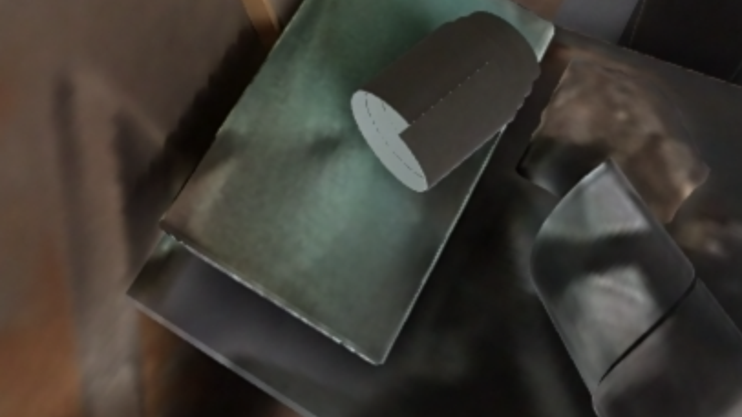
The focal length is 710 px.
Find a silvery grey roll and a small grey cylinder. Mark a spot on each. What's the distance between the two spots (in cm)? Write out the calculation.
Silvery grey roll: pixel (695, 394), depth ≈ 15.7 cm
Small grey cylinder: pixel (426, 103), depth ≈ 18.1 cm
Gap across the image ≈ 8.5 cm
Depth gap = 18.1 - 15.7 = 2.4 cm
Total distance = √(gap across the image² + depth gap²) = √(8.5² + 2.4²) = 8.8 cm
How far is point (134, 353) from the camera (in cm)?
25.9
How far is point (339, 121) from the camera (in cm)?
21.5
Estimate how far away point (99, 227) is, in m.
0.210
